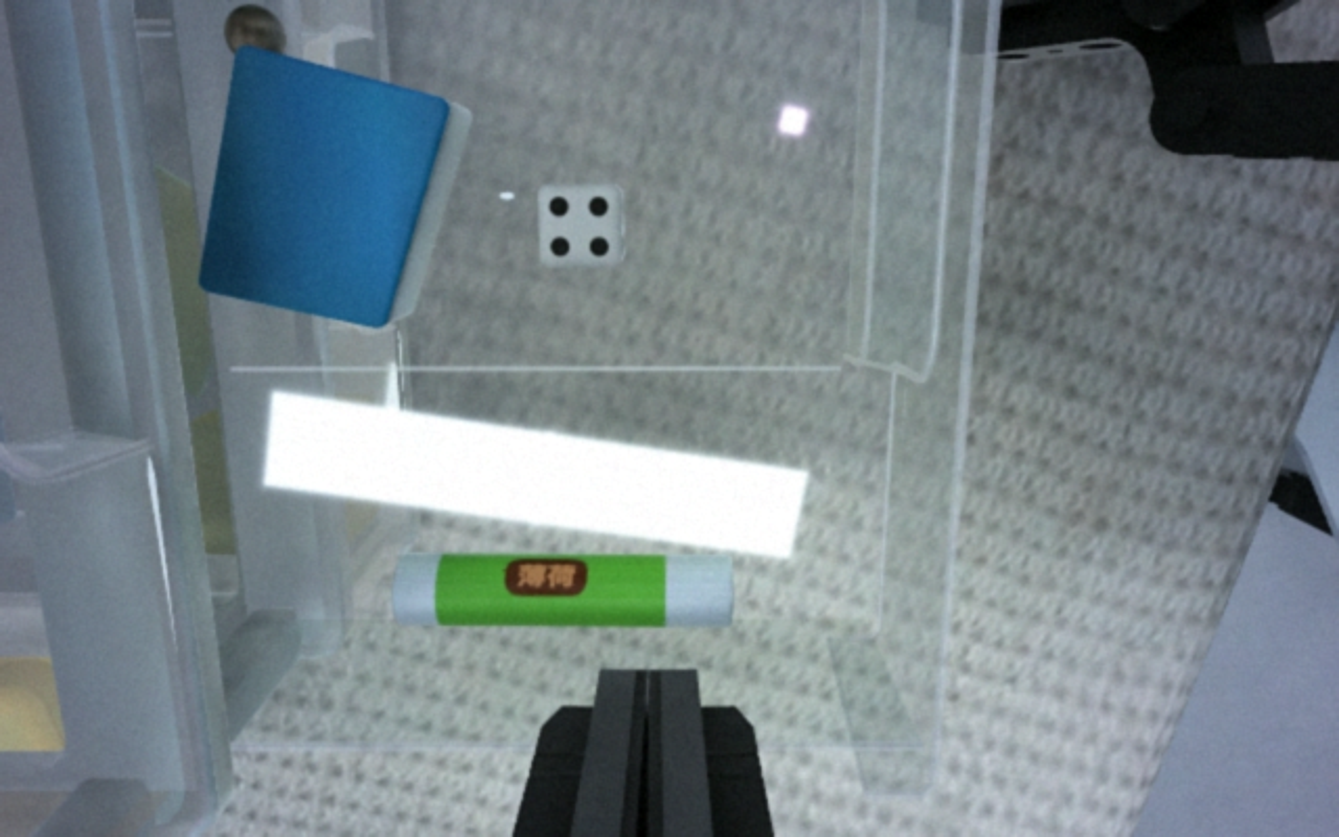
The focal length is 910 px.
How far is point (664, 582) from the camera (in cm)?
19.1
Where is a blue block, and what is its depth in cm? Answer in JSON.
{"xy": [375, 168], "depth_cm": 16.3}
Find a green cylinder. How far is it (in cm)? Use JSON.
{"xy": [568, 584], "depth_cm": 19.1}
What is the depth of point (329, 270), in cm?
16.8
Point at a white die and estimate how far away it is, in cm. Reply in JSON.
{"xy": [588, 210], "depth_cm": 17.1}
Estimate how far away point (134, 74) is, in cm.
12.7
